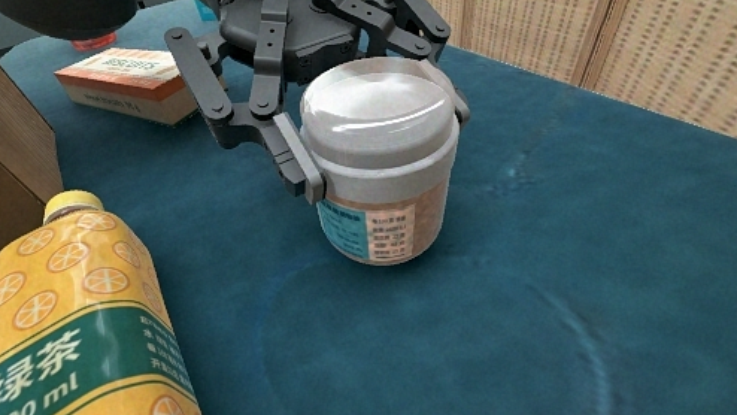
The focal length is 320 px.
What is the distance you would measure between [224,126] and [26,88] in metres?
0.63

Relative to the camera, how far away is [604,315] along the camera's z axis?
159 mm

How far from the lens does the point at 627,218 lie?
19.5 cm

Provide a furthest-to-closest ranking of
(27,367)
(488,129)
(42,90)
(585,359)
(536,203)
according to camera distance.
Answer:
1. (42,90)
2. (488,129)
3. (536,203)
4. (585,359)
5. (27,367)

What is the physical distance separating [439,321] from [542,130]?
17.6cm

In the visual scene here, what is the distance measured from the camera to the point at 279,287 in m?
0.18

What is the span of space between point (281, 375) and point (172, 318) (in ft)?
0.23

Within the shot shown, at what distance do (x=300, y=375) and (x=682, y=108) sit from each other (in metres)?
0.86

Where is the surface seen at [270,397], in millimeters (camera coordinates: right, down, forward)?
(-44, 81, 140)

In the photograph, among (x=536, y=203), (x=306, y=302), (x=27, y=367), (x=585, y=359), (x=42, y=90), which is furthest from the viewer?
(x=42, y=90)

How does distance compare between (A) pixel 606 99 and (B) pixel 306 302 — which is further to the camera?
(A) pixel 606 99

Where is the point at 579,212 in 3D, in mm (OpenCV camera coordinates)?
(117, 2, 200)

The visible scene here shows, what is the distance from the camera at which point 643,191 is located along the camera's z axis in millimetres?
207

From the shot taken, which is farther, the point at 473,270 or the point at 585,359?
the point at 473,270

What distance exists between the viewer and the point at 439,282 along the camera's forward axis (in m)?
0.17

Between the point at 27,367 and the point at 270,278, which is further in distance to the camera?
the point at 270,278

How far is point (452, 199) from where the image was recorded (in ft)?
0.70

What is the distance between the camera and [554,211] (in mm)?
202

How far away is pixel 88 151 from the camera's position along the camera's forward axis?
0.984ft

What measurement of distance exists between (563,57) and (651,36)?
204 millimetres

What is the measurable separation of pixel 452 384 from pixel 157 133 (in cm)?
34.3

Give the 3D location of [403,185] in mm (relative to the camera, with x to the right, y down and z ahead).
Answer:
(12, -9, 128)

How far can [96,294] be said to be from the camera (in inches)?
4.52
